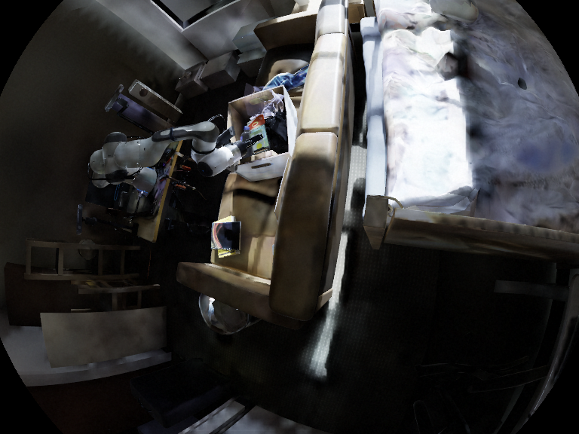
The brown sofa backrest located at <298, 198> and the wooden seat located at <102, 289> sit about 79.3 inches from each other.
In this image, the depth of the wooden seat located at <102, 289> is roughly 53.8 inches.
The scene depth at the dark spiral notebook located at <220, 236> is 45.1 inches.
The z-distance from the camera to pixel <220, 353> is 62.8 inches.
From the viewpoint of this photo, the brown sofa backrest located at <298, 198> is 25.2 inches away.
